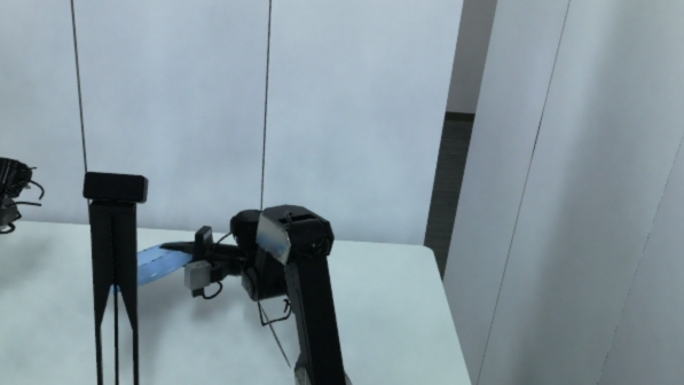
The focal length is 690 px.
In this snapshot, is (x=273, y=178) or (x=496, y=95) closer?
(x=273, y=178)

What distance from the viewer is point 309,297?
1029 millimetres

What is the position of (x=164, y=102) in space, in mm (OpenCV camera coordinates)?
(-388, -196, 1495)

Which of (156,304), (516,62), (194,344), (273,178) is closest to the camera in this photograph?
(194,344)

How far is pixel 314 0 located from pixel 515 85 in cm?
75.1

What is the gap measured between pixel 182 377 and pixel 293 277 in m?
0.32

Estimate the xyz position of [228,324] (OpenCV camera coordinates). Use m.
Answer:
(-0.222, 0.259, 1.340)

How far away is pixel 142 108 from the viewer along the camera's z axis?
1499 mm

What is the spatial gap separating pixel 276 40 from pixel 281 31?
22mm

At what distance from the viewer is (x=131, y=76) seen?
4.806 ft

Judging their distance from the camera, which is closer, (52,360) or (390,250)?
(52,360)

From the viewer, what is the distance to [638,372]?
1152 mm

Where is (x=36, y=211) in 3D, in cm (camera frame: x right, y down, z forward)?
(-72.0, 4.4, 161.0)

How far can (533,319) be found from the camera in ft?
5.43

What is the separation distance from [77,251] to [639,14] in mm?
1243

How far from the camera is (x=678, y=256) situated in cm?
105.8

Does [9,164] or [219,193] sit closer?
[9,164]

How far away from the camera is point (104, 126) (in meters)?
1.51

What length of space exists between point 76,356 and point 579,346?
97.0cm

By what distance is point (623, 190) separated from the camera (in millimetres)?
1247

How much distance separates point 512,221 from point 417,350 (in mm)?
660

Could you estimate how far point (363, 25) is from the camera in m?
1.43

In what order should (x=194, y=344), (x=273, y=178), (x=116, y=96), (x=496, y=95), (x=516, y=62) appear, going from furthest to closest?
1. (x=496, y=95)
2. (x=516, y=62)
3. (x=273, y=178)
4. (x=116, y=96)
5. (x=194, y=344)
